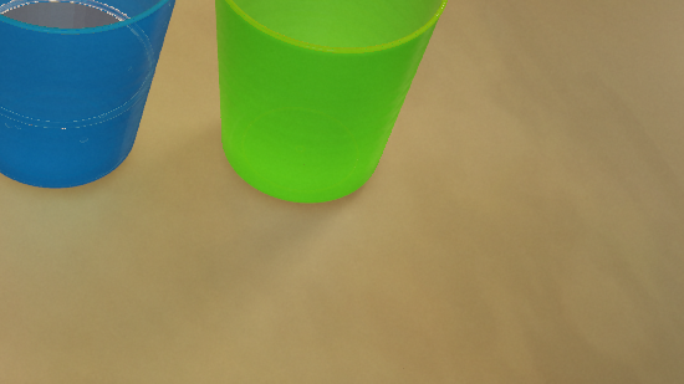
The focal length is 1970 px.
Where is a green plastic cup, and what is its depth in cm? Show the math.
Position in the image: (338, 49)
Opposite edges: (217, 53), (428, 41)
Span in pixels = sqrt((428 - 217)^2 + (53 - 41)^2) = 211 px
Real span ≈ 6.7 cm
Depth = focal length * real span / span in pixels = 1970 * 6.7 / 211 = 62.6 cm
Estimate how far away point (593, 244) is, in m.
0.655
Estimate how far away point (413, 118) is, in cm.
68.8
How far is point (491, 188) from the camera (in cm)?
66.8
